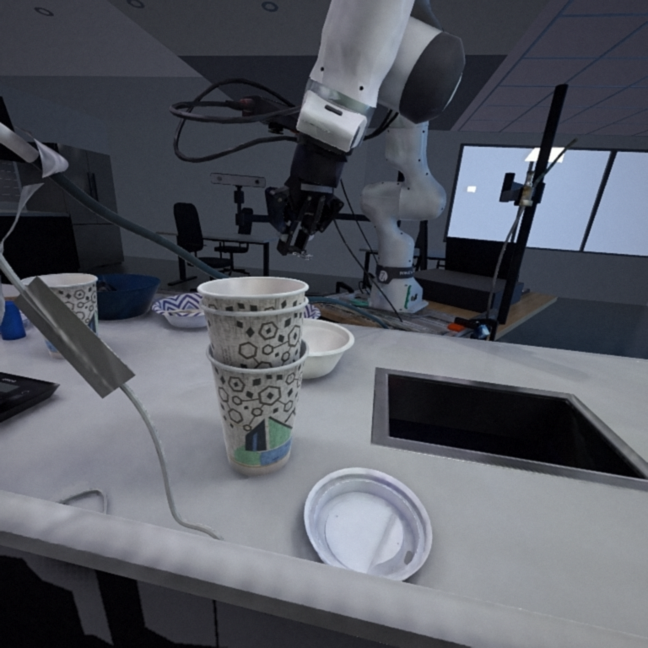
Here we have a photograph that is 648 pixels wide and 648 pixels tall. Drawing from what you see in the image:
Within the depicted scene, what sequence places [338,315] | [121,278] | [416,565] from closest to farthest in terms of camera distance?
[416,565]
[121,278]
[338,315]

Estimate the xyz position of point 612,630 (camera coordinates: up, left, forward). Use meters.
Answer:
(-0.103, -0.097, 0.107)

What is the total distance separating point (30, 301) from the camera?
13.1cm

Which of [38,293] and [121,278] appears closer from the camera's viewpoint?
[38,293]

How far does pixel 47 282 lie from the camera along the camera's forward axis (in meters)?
0.48

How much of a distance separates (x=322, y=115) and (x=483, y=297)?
1099mm

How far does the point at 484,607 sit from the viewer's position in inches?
4.36

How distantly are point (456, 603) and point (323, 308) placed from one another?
3.619 feet

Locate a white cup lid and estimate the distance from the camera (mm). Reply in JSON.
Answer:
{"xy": [348, 526], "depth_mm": 244}

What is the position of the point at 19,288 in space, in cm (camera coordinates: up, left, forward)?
(1.4, 12.4, 13.0)

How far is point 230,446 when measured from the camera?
11.06 inches

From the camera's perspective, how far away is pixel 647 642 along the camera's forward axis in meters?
0.10

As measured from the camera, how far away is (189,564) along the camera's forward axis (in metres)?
0.12

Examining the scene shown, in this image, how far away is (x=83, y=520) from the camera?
0.429 ft

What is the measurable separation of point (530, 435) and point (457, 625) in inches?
18.37

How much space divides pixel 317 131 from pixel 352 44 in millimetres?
92

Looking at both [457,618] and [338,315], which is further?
[338,315]

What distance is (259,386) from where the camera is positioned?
9.66 inches
